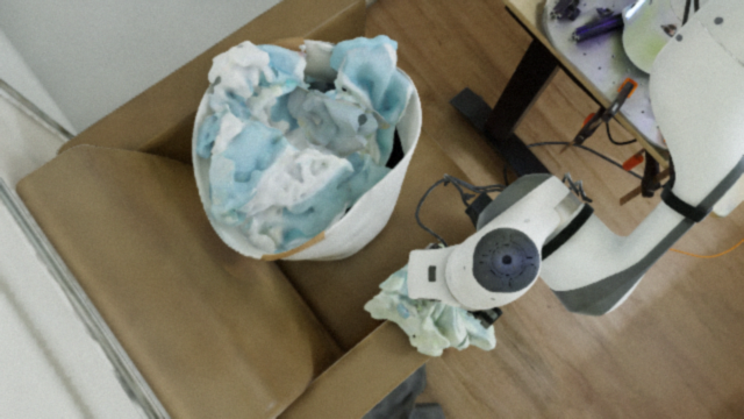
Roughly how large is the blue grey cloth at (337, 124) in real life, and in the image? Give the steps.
True span ≈ 16.6 cm
Edge pixels: (288, 103), (365, 136)
Apparent span = √((365 - 288)² + (136 - 103)²) = 84 px
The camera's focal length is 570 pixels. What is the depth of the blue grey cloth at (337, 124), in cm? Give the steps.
Depth = focal length × true span / apparent span = 570 × 16.6 / 84 = 112.6 cm
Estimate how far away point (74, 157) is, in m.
0.955
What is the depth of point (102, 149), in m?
1.004
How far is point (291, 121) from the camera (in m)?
1.124
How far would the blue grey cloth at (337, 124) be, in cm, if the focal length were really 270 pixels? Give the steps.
Depth = focal length × true span / apparent span = 270 × 16.6 / 84 = 53.4 cm
